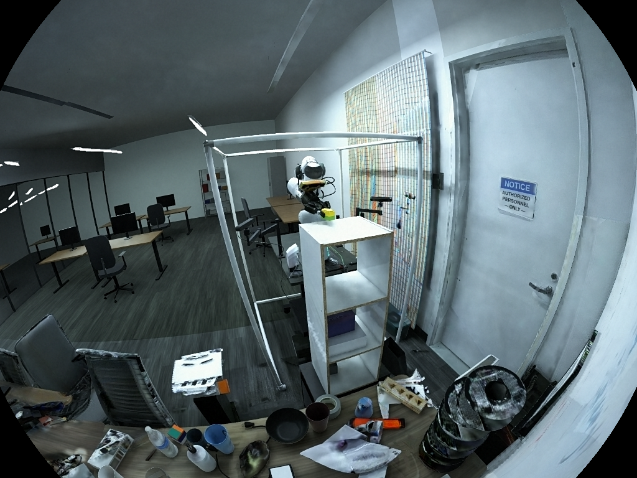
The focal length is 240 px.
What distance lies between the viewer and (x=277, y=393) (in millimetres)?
1655

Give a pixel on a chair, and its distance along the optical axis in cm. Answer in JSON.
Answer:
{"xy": [129, 396], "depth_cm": 68.2}

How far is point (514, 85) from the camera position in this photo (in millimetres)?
925

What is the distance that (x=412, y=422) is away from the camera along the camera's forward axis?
2.422 ft

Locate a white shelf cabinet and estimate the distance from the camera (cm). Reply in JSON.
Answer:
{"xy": [318, 289], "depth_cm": 96.0}

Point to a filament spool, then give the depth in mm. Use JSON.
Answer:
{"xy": [441, 469], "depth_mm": 499}

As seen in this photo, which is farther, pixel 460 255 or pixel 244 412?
pixel 460 255

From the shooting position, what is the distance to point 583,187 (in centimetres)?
63.3

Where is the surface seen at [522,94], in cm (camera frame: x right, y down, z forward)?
(123.2, -87.2, 89.7)

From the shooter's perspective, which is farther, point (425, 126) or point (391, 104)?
point (391, 104)

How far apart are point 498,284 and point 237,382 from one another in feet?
7.240

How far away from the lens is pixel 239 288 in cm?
134.0

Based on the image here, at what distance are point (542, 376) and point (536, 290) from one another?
0.548 metres

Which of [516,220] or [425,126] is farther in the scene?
[425,126]

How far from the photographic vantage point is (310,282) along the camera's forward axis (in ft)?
3.529

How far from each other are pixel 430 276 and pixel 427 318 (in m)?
0.426

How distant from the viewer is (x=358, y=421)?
770 millimetres

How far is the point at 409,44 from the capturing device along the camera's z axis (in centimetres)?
151.5

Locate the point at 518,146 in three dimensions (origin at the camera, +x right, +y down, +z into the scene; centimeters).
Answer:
(123.3, -57.0, 105.6)

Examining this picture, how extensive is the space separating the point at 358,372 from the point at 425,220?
1239 millimetres
